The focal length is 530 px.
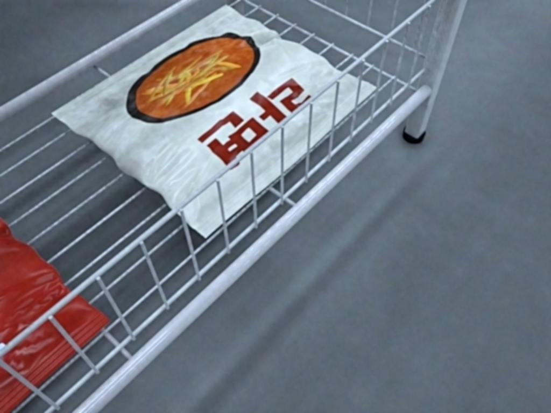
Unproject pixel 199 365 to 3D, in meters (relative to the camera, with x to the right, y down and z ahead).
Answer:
(-0.057, 0.119, 0.392)

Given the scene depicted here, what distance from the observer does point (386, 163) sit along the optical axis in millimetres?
505

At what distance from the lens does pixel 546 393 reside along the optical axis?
376mm

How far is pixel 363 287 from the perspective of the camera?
0.428m

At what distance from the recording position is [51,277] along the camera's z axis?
1.101ft

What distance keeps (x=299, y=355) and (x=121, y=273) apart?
163 mm

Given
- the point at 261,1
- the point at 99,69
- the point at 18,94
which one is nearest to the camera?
the point at 99,69

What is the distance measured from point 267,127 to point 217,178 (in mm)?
132

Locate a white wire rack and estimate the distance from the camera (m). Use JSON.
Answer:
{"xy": [418, 112], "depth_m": 0.489}

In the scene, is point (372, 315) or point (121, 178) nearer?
point (372, 315)

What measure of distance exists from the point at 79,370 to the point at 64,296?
92 mm

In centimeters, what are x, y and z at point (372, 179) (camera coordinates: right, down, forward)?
(9.1, -2.5, 49.4)

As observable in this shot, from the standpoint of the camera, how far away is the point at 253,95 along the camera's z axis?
415 millimetres

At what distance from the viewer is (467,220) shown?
465mm

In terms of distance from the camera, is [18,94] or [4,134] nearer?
[4,134]

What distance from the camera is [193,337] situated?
40.5 centimetres

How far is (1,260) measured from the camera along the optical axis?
0.333m
